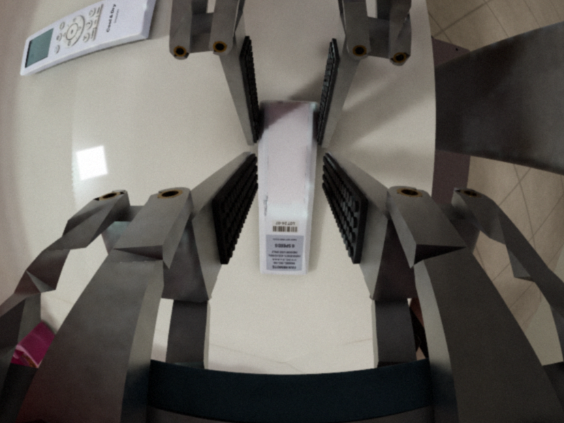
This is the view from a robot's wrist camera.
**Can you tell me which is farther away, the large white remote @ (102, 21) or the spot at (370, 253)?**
large white remote @ (102, 21)

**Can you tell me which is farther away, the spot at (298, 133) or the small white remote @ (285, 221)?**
small white remote @ (285, 221)

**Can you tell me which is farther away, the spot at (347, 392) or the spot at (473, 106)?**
spot at (473, 106)

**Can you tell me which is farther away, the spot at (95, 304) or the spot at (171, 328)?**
spot at (171, 328)

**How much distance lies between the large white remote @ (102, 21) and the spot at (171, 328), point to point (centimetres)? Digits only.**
24.4

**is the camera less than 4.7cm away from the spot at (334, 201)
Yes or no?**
no

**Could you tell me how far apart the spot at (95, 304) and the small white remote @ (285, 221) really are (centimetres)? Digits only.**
16.7

